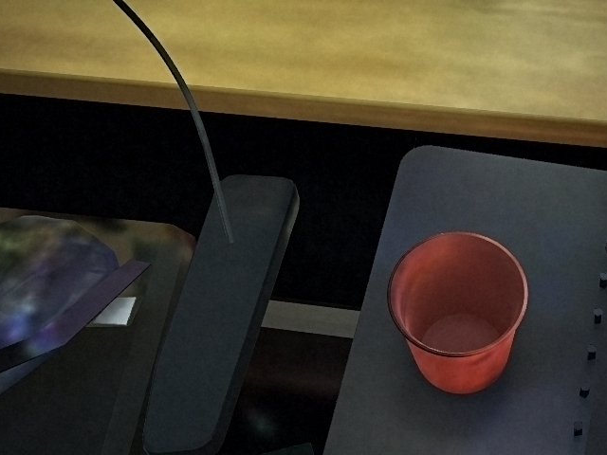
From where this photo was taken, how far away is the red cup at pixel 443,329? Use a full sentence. From where the picture was taken, the red cup at pixel 443,329 is about 84.9 centimetres away.
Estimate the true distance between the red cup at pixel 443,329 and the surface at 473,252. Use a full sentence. The estimated distance from the surface at 473,252 to the red cup at pixel 443,329 is 7.4 centimetres.
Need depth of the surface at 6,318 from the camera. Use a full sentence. From the lens, the surface at 6,318 is about 111.2 centimetres away.
